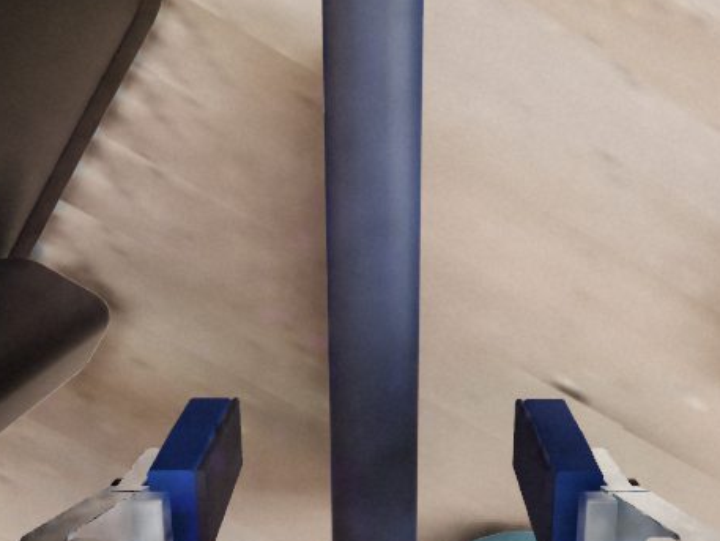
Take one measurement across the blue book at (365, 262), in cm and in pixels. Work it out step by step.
Real size ≈ 2.1 cm
Endpoints: (326, 262), (420, 262)
Apparent size = 420 - 326 = 94 px
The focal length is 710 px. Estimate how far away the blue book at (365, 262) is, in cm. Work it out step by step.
Depth = focal length × real size / apparent size = 710 × 2.1 / 94 = 15.9 cm
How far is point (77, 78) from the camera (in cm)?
23.6
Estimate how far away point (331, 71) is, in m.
0.15
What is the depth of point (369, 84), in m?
0.14
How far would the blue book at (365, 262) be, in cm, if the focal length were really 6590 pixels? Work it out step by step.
Depth = focal length × real size / apparent size = 6590 × 2.1 / 94 = 147.2 cm
